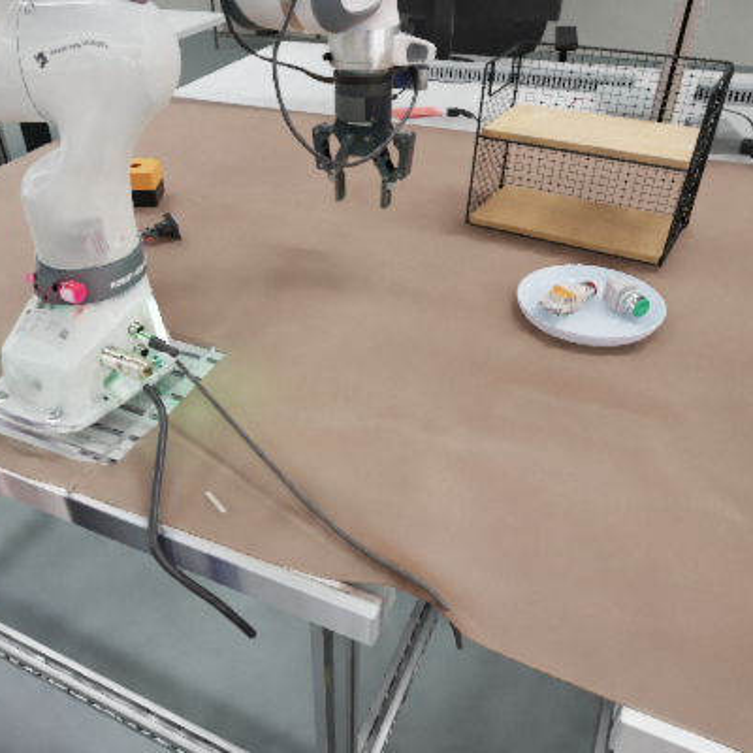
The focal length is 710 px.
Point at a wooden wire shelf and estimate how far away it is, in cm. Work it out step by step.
Pixel: (633, 138)
Edges: (476, 136), (705, 165)
Size in the image = √((705 − 476)² + (165 − 136)²) = 231 px
Real size ≈ 34.0 cm
Depth = focal length × real size / size in the image = 710 × 34.0 / 231 = 104.5 cm
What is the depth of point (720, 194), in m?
1.237
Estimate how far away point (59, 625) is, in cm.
145.4
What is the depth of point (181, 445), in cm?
76.9
